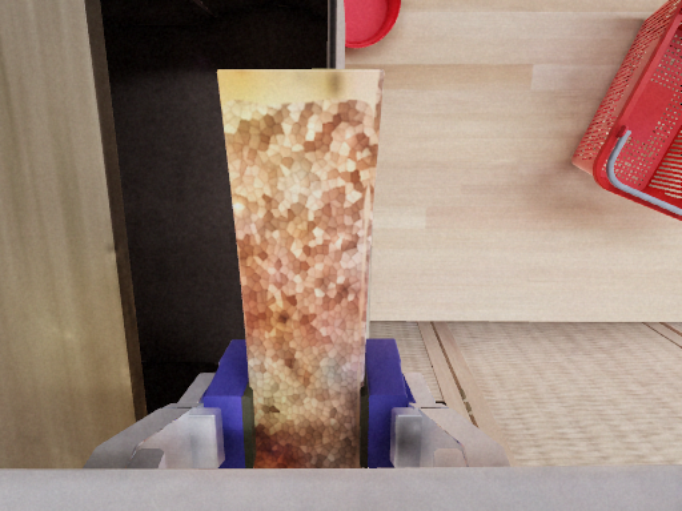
Given 6 centimetres, is pixel x=204, y=410 nearer the camera than that? no
How far off is pixel x=492, y=60 from the red basket near x=638, y=89? (in centimeters) No need to be exact. 20 centimetres
How far does the camera sit from the red basket near x=638, y=89? (in centimeters) No need to be exact. 52 centimetres
Pixel x=380, y=301: more than 120 centimetres from the lens or not? no
